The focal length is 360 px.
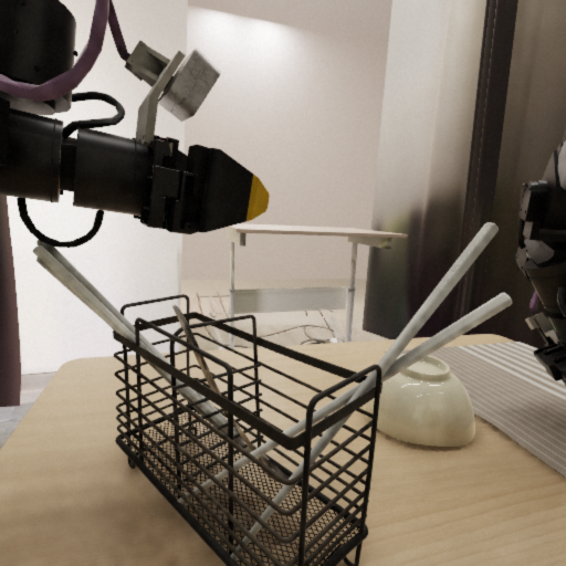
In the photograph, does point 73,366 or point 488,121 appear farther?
point 488,121

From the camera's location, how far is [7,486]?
291mm

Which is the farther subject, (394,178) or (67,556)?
(394,178)

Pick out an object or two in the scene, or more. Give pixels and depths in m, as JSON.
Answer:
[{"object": "black wire basket", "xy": [328, 420], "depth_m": 0.176}, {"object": "white chopstick", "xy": [459, 265], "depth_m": 0.206}]

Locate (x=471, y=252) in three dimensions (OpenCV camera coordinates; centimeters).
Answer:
(10.7, -1.7, 20.6)

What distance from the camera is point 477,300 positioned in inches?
62.25

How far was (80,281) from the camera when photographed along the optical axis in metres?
0.284

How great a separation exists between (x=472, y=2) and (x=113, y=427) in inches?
84.07

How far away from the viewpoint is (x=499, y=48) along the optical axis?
140.5 cm

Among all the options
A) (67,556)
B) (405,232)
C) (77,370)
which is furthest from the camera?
(405,232)

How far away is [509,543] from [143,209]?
36.2 cm

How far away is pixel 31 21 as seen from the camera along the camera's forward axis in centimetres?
22.3

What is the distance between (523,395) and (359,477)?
387 mm

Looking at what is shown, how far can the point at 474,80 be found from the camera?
1.611 m

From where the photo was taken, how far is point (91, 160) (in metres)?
0.245

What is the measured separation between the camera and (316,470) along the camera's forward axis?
327 millimetres

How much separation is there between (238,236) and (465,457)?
4.534 ft

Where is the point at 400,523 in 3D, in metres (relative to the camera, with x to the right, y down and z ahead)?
(0.089, 0.182, 0.274)
